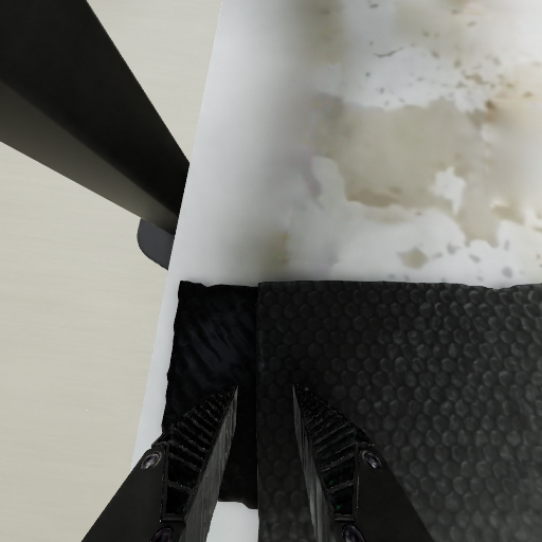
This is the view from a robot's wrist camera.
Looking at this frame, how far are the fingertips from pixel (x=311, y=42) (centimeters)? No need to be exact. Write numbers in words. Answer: thirty-four centimetres
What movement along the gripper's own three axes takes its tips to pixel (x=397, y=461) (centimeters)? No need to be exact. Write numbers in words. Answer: right: nine centimetres, down: four centimetres and forward: one centimetre
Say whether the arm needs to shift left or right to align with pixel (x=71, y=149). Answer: left
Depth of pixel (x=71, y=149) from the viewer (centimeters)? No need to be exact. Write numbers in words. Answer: twenty-one centimetres
